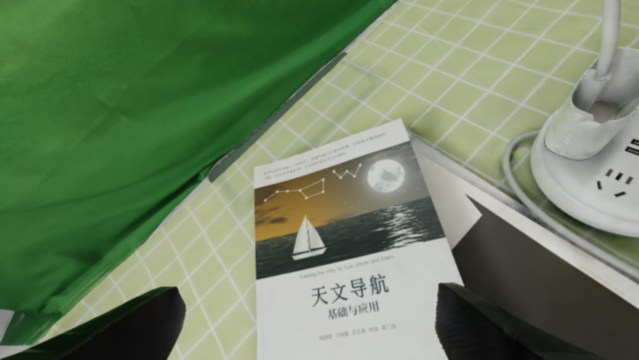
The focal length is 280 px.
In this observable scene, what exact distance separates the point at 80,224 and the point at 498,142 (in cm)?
53.7

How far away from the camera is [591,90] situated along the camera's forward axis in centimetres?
21.6

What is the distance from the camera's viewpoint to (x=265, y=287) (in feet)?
0.909

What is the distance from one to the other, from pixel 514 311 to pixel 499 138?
0.569ft

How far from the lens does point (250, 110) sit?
43.2 centimetres

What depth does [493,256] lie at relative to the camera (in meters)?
0.251

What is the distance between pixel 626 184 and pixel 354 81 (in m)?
0.311

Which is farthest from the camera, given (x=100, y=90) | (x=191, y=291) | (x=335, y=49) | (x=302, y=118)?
(x=335, y=49)

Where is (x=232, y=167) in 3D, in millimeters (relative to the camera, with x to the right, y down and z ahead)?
(-132, -20, 425)

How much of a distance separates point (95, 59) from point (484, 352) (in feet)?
1.272

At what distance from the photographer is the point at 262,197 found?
32.7 centimetres

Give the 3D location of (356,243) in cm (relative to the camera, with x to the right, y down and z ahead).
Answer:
(3.5, 6.1, 26.8)

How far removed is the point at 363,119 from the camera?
380mm

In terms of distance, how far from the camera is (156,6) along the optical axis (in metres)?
0.293

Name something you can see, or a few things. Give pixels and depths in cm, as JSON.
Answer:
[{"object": "grey power cord", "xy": [611, 257], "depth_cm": 21.0}]

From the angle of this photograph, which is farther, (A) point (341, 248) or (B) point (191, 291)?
(B) point (191, 291)

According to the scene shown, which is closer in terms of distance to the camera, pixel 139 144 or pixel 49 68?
pixel 49 68

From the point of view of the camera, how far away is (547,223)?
9.54 inches
